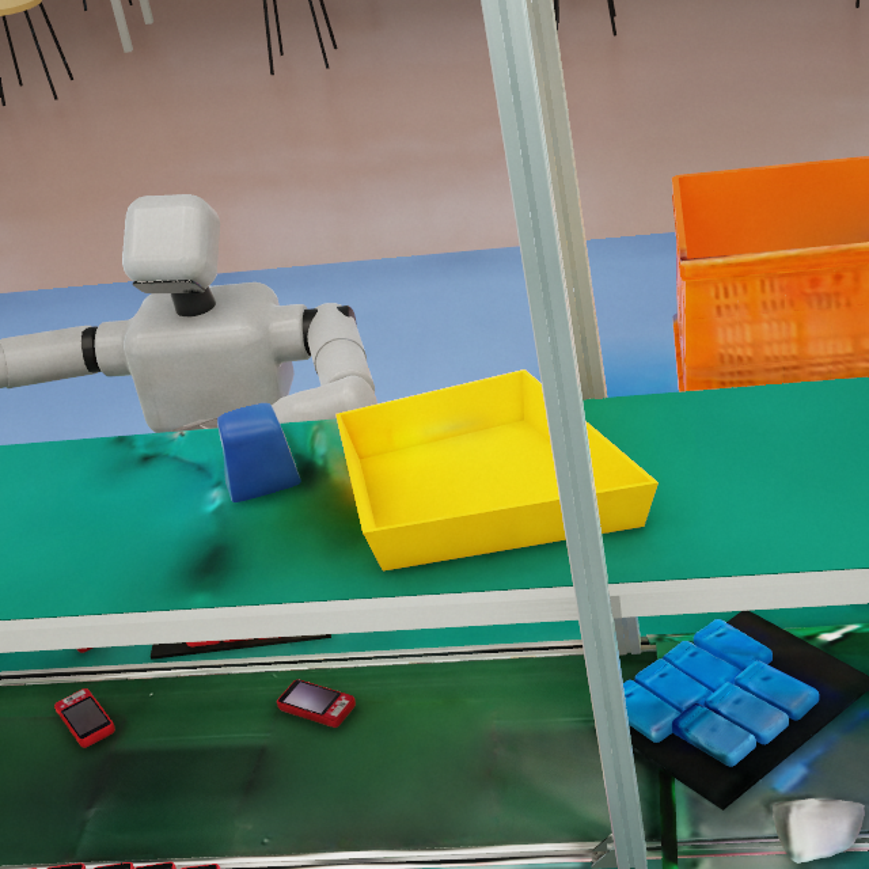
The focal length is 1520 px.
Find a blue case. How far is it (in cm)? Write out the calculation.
Pixel: (739, 706)
Edge pixels: (716, 691), (779, 733)
Apparent size = √((779 - 716)² + (733 - 691)²) = 76 px
Actual size ≈ 11.7 cm
Distance from the camera = focal length · actual size / apparent size = 1520 · 11.7 / 76 = 234.0 cm
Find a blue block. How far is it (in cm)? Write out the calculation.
Pixel: (251, 465)
Edge pixels: (239, 409), (267, 494)
Apparent size = √((267 - 239)² + (494 - 409)²) = 89 px
Actual size ≈ 12.6 cm
Distance from the camera = focal length · actual size / apparent size = 1520 · 12.6 / 89 = 215.2 cm
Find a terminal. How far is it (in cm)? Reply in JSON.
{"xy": [337, 710], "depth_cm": 243.8}
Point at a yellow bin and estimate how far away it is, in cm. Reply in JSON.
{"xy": [440, 478], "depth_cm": 210.4}
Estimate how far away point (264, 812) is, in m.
2.305
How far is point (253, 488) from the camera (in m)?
2.129
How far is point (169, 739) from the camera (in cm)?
247.2
